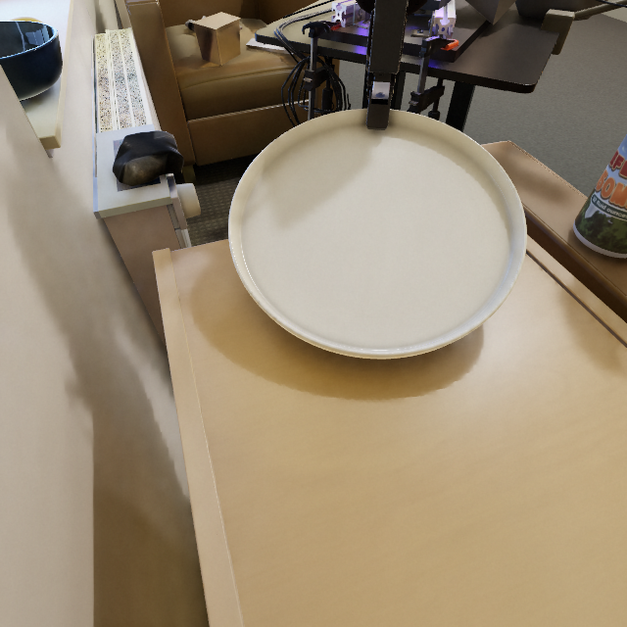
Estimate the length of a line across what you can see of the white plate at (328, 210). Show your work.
Real size ≈ 26.7 cm
Edge pixels: (228, 233), (526, 233)
Size in the image = 526 - 228 = 298 px
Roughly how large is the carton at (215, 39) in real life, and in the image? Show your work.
Real size ≈ 16.8 cm
Edge pixels: (199, 44), (239, 33)
Size in the image = √((239 - 199)² + (44 - 33)²) = 41 px
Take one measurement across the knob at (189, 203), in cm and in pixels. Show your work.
Real size ≈ 6.0 cm
Edge pixels: (184, 184), (193, 216)
Size in the image = √((193 - 184)² + (216 - 184)²) = 33 px
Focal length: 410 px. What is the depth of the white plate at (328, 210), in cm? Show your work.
Distance from the camera = focal length × real size / size in the image = 410 × 26.7 / 298 = 36.7 cm
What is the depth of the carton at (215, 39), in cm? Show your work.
Distance from the camera = focal length × real size / size in the image = 410 × 16.8 / 41 = 168.0 cm
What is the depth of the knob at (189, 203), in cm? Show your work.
Distance from the camera = focal length × real size / size in the image = 410 × 6.0 / 33 = 74.5 cm
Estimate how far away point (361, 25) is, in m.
0.880
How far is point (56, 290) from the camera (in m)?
0.441
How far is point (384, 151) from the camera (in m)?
0.416
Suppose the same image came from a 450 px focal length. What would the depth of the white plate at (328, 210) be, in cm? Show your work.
Distance from the camera = focal length × real size / size in the image = 450 × 26.7 / 298 = 40.3 cm
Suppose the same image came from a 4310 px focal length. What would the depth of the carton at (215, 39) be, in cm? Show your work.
Distance from the camera = focal length × real size / size in the image = 4310 × 16.8 / 41 = 1766.0 cm
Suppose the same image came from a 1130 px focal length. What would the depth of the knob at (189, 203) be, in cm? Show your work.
Distance from the camera = focal length × real size / size in the image = 1130 × 6.0 / 33 = 205.5 cm
